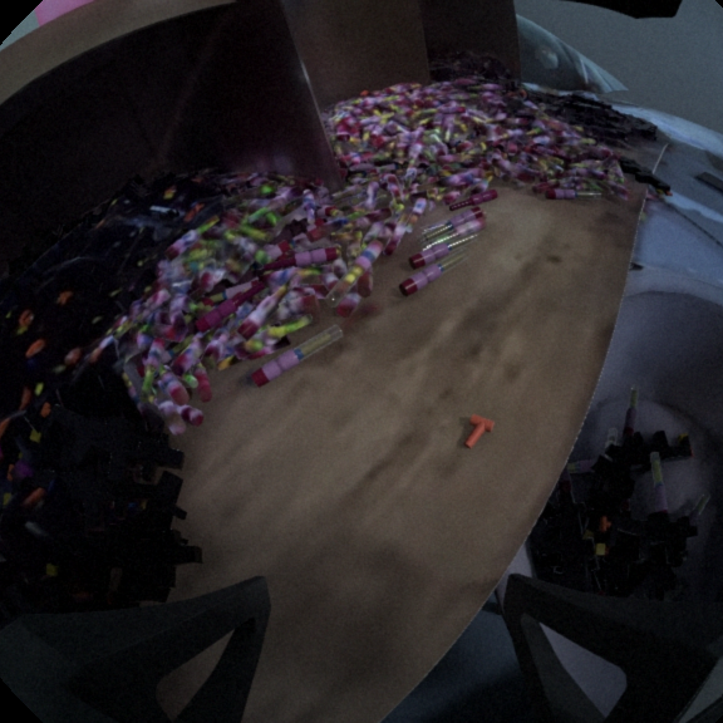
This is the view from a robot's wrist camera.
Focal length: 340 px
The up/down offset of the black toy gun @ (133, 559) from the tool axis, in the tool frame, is 1.0 inches down.
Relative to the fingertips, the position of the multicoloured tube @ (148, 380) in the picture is higher.
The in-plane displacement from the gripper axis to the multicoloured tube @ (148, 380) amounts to 6.1 inches to the left and 2.4 inches up.
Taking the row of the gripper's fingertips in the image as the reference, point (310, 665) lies below it.
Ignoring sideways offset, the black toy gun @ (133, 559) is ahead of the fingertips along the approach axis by 1.3 inches.
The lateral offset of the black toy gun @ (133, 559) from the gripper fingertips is 4.9 inches to the left.
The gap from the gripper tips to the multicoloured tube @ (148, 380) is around 7.7 inches.
